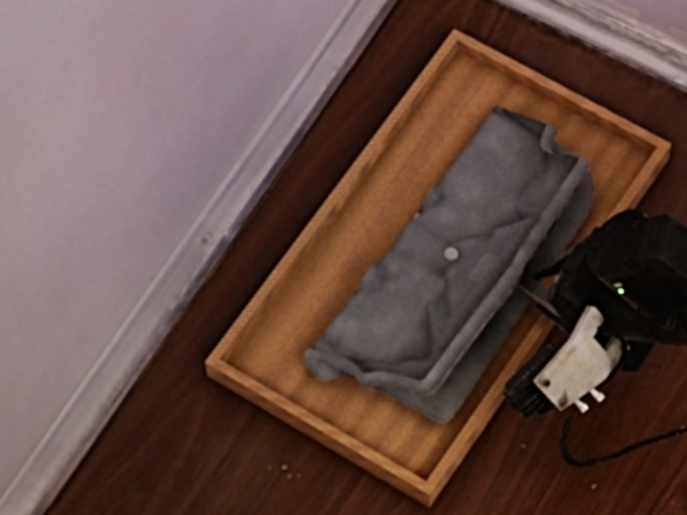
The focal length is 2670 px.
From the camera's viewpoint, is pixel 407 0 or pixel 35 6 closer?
pixel 35 6

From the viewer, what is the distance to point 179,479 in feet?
6.864

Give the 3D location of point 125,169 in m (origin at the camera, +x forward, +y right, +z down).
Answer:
(2.019, -0.165, -0.067)

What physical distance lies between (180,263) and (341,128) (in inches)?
7.04

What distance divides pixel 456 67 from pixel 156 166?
1.026 feet

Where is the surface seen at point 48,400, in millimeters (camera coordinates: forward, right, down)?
(2102, -232, 112)

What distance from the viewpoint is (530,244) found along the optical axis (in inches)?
82.75

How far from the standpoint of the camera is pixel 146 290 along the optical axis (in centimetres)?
219.0

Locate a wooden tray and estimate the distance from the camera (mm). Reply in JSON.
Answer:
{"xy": [325, 213], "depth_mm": 2171}

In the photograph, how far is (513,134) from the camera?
7.201 feet

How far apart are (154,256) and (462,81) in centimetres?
30.3

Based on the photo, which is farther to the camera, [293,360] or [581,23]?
[581,23]

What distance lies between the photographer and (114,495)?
82.17 inches

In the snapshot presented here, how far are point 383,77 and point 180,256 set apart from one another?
23.4cm

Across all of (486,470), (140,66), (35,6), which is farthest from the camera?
(486,470)

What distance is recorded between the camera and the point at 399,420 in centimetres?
210.2

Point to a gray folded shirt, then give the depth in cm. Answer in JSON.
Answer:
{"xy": [413, 325], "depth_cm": 211.7}

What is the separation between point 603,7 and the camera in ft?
7.662

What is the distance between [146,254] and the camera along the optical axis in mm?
2149
